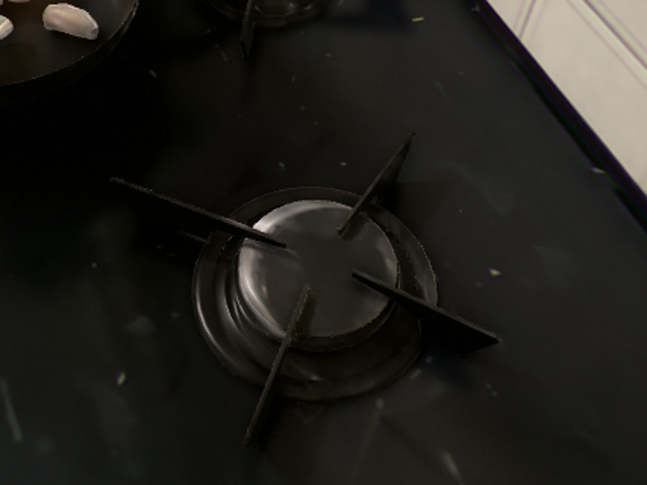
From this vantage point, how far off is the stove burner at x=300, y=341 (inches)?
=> 17.1
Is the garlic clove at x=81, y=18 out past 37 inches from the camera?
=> no
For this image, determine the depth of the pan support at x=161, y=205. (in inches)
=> 18.3
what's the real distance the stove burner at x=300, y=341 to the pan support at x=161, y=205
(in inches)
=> 4.5
